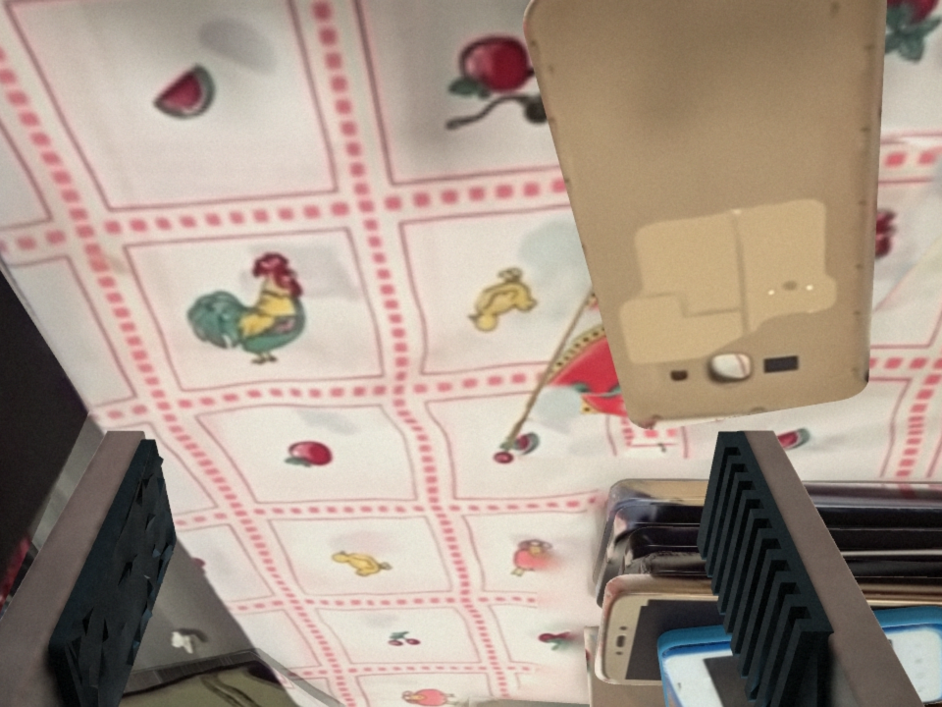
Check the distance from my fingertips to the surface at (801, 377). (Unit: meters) 0.181
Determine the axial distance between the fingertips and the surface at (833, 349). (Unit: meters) 0.122
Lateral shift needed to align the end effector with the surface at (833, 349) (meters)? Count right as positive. +0.120
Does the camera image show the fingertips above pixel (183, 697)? yes
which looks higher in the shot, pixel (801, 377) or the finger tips pixel (801, 377)
